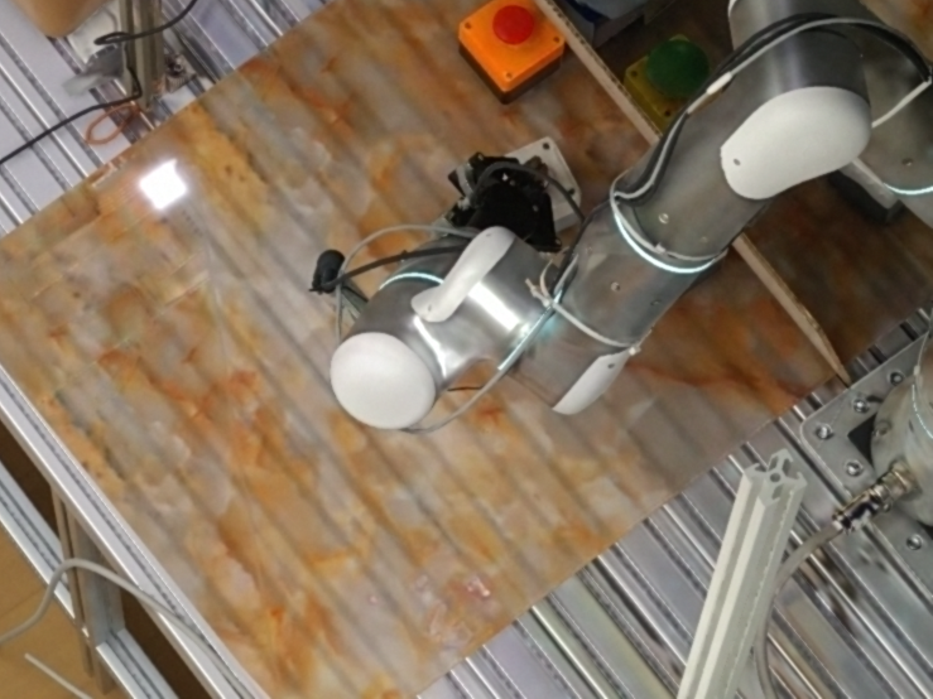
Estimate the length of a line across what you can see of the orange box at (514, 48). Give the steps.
Actual span: about 9.5 cm
Edges: (481, 8), (541, 80)
Span in the image = sqrt((541 - 481)^2 + (80 - 8)^2) = 94 px
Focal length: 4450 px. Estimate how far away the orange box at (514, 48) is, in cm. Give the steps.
Distance = focal length * actual span / span in the image = 4450 * 9.5 / 94 = 449.7 cm
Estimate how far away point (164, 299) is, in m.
4.272
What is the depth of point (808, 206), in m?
4.302
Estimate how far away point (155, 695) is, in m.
4.717
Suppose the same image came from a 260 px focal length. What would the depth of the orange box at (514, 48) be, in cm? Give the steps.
Distance = focal length * actual span / span in the image = 260 * 9.5 / 94 = 26.3 cm
